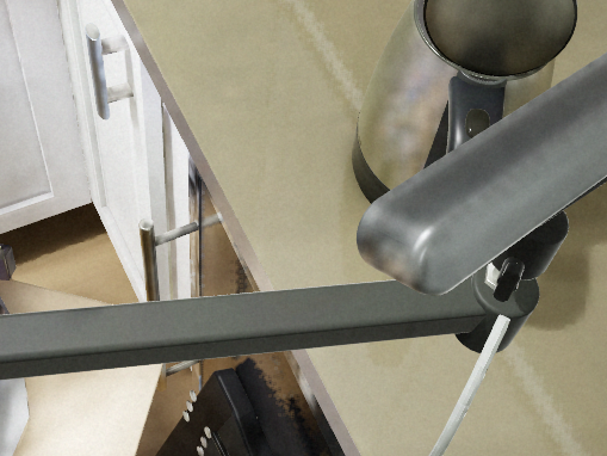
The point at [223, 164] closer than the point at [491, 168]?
no
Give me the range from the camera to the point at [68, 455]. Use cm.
84.4
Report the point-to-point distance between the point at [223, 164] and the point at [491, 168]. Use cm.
45.3
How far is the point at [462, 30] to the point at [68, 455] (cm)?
49.9
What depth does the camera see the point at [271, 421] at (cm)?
105.7
